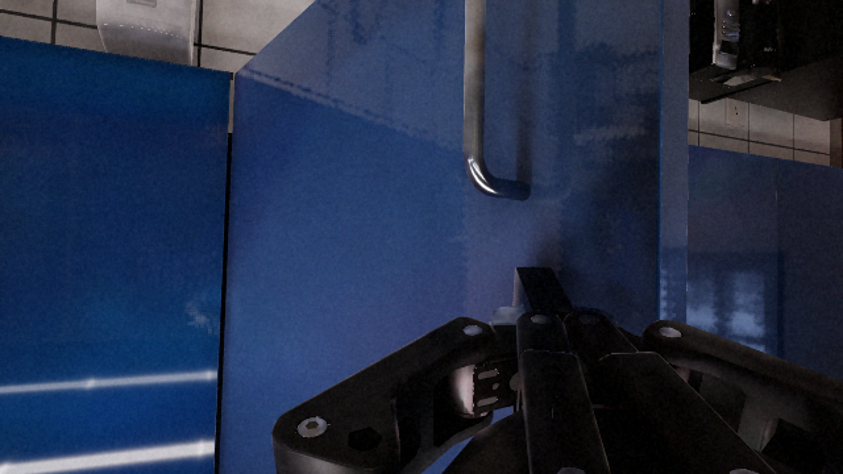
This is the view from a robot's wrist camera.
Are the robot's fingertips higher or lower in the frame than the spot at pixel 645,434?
Higher.
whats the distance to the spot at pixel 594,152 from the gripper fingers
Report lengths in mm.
53 millimetres.
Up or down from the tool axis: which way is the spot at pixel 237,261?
Down.
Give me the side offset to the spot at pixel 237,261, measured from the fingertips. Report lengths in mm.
Left by 223 millimetres.
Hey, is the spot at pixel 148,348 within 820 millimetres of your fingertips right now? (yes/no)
Yes.
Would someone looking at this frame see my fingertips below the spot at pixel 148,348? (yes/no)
No.
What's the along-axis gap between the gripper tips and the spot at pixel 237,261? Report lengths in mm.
259 millimetres.
